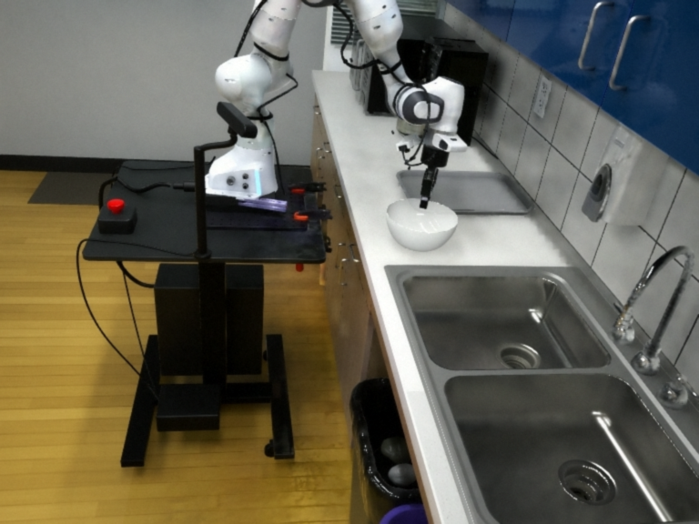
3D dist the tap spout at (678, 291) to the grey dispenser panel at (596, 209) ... 1.0 ft.
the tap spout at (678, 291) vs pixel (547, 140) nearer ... The tap spout at (678, 291).
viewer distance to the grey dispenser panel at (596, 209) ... 4.9 ft.
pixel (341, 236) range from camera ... 7.5 ft.
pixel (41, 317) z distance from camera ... 8.6 ft.
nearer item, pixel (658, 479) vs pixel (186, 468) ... Pixel (658, 479).
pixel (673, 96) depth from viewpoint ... 2.8 ft.
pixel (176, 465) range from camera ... 6.7 ft.
